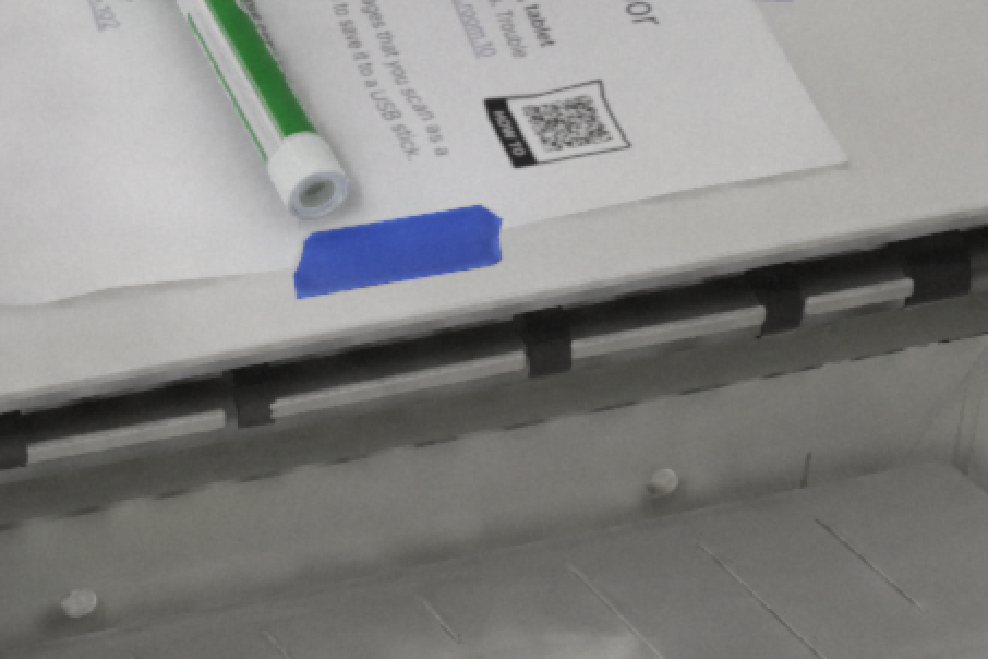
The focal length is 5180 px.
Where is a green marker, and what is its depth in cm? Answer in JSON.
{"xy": [256, 88], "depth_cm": 143.8}
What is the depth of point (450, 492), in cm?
146.9
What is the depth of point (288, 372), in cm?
142.4
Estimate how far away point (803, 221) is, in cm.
143.9
